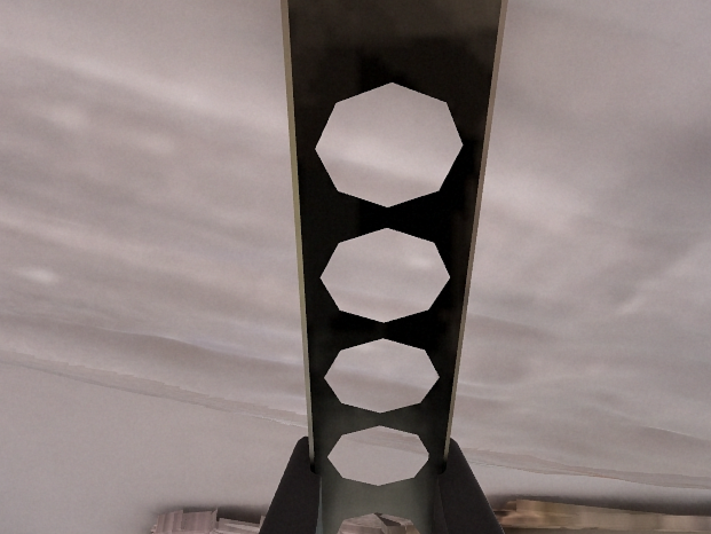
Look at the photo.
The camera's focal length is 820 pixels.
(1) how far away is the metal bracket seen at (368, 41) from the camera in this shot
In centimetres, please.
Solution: 6.2 cm.
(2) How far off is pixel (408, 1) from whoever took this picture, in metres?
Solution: 0.060 m.
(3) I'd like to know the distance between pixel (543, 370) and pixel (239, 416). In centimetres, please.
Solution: 9.6 cm.
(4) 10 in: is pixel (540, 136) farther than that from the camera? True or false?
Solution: False.
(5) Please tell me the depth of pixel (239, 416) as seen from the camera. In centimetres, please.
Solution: 24.3 cm.
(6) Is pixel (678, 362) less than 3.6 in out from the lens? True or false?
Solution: False.
